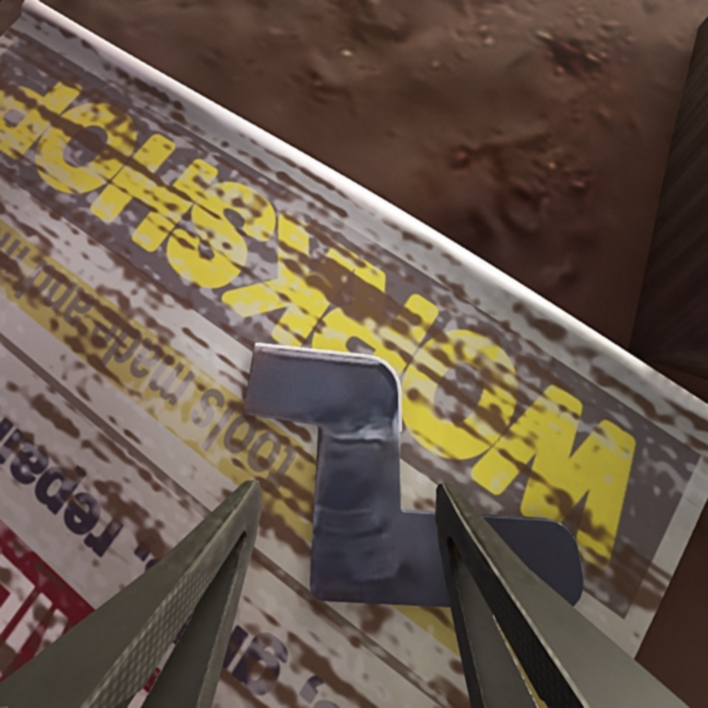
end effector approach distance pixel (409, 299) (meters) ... 0.063
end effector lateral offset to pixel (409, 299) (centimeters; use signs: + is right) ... +2.9
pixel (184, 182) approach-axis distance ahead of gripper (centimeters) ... 10.1
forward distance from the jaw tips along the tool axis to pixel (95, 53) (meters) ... 0.151
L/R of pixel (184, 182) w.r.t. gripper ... left
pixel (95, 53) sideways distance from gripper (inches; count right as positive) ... -6.1
